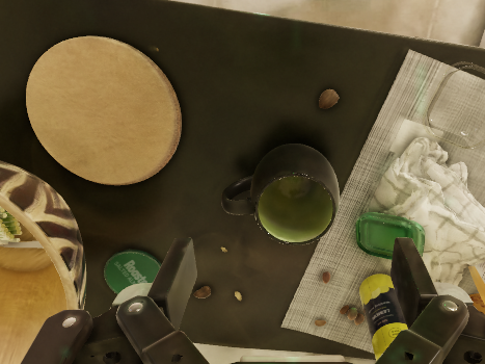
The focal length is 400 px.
### The surface at (128, 127) — depth? In m, please. Just the number.
0.495

### Looking at this photo, what's the depth of the round tan board seen at (84, 85)? In m, please. Just the number.
0.474

### Which way is the clear plastic container seen at (458, 120) from the fingertips, left or right, and how far? In m, please.
right: 0.206

### Quick one: depth of the clear plastic container seen at (458, 120)? In m, please. Just the number.
0.503

### Gripper needs to go left or right to reach the dark mug seen at (281, 187)?
left

### Which way is the surface at (296, 130) from the fingertips, left or right, and how far? In m, please.
right: 0.004

